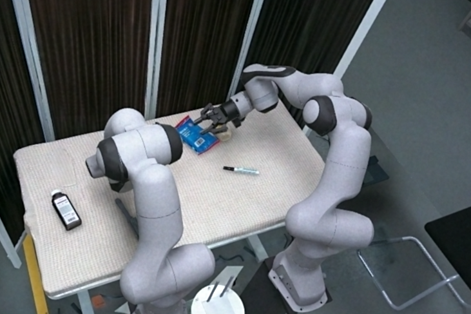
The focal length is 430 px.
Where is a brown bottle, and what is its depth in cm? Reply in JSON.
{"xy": [60, 207], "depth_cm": 154.6}
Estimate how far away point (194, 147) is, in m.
1.800
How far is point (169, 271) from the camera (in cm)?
108.2
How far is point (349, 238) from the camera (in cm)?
123.1
